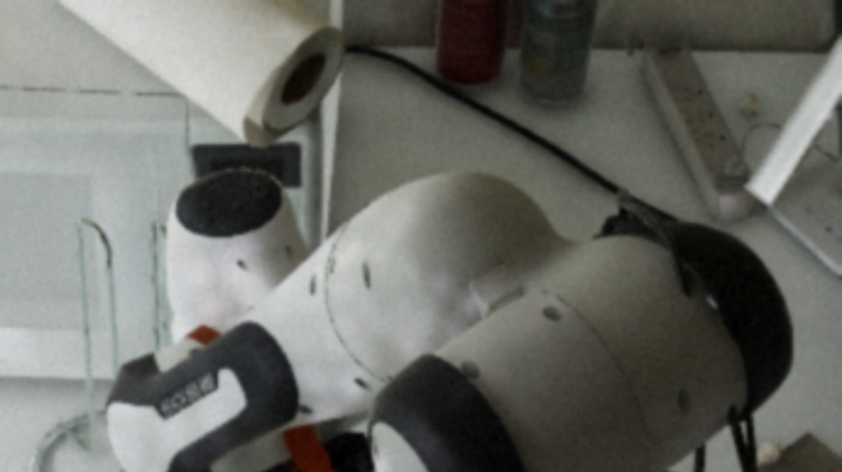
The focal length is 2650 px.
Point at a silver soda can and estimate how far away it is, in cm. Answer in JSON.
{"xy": [571, 35], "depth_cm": 239.5}
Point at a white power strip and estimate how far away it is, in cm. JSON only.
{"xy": [689, 99], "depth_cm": 241.5}
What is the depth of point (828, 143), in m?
2.426
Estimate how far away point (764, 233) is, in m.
2.352
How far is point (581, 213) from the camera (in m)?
2.372
